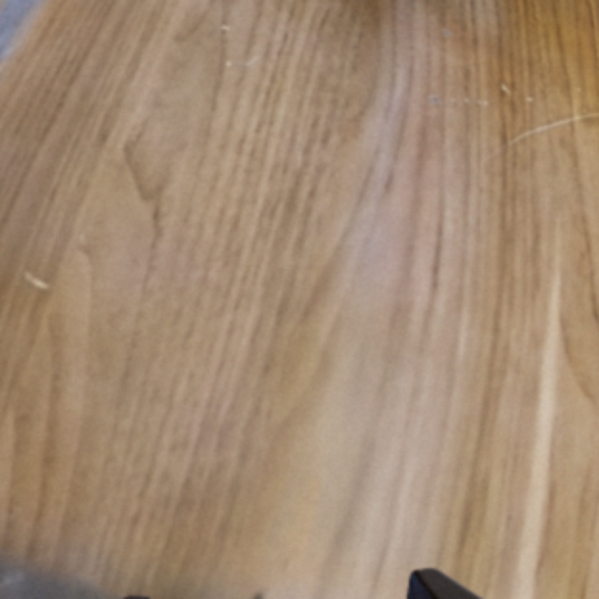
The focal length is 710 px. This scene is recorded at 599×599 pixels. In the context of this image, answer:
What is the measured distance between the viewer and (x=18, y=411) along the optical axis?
21.2 cm

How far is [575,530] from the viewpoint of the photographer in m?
0.222

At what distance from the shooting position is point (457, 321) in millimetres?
249

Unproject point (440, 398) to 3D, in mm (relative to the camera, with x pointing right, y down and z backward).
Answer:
(47, 34, -236)

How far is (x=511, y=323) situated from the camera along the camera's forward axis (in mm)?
252

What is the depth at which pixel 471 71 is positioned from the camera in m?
0.304

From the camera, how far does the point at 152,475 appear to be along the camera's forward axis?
211 millimetres

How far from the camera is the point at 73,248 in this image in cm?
23.9

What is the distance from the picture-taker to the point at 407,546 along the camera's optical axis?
21.3cm

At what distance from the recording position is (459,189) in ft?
0.900

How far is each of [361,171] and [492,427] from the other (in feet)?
0.356

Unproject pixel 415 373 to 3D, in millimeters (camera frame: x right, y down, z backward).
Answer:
(39, 26, -239)

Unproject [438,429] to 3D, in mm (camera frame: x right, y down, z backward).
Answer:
(46, 44, -231)
